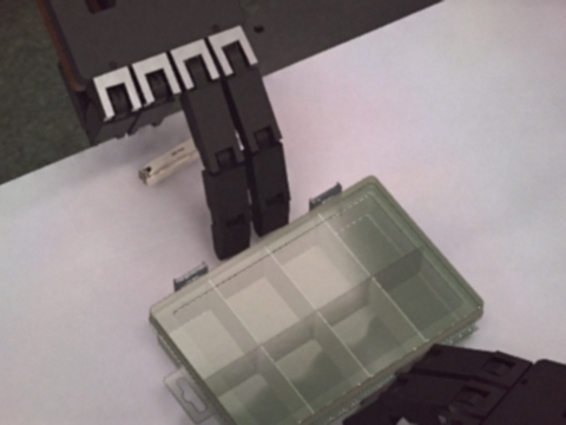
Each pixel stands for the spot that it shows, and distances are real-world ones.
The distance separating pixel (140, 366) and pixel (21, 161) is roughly 0.90 m.
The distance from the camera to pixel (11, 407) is 1.34 m.
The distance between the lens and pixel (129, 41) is 1.30 m.
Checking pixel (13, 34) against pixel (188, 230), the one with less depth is pixel (188, 230).
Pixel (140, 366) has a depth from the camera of 1.36 m.
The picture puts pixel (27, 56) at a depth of 2.30 m.
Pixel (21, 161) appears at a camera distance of 2.22 m.
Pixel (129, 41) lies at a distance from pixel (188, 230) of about 0.18 m.
